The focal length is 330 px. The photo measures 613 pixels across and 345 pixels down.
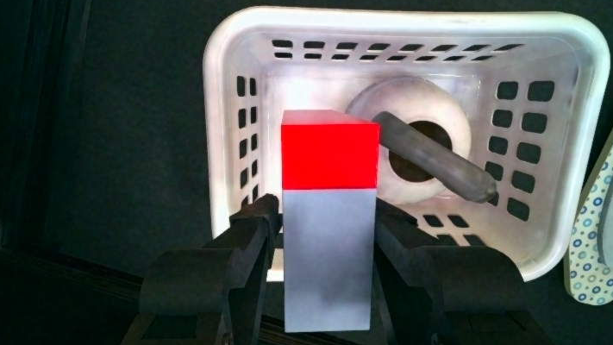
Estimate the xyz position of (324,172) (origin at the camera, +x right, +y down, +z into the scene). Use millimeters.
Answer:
(6, 0, 115)

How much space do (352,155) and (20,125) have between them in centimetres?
36.0

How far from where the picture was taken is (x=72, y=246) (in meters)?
0.37

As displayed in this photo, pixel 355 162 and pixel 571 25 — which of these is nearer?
pixel 355 162

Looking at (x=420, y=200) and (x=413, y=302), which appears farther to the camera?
(x=420, y=200)

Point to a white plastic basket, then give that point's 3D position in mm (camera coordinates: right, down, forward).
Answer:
[244, 40], at (-43, -91, 228)

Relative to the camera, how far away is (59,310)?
0.34 m

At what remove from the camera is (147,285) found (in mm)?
74

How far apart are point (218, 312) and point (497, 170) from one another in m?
0.37

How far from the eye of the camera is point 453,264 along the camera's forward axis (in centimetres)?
7.7

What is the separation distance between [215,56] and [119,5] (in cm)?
17.2

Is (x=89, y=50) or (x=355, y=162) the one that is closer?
(x=355, y=162)

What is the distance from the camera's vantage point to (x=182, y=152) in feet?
1.14

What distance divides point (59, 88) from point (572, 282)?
1.861 feet

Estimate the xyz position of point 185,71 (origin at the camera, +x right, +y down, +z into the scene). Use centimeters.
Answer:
(-12.0, -10.0, 32.8)

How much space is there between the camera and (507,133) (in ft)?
1.00

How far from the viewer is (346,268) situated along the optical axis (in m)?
0.12

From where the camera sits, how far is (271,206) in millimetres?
133
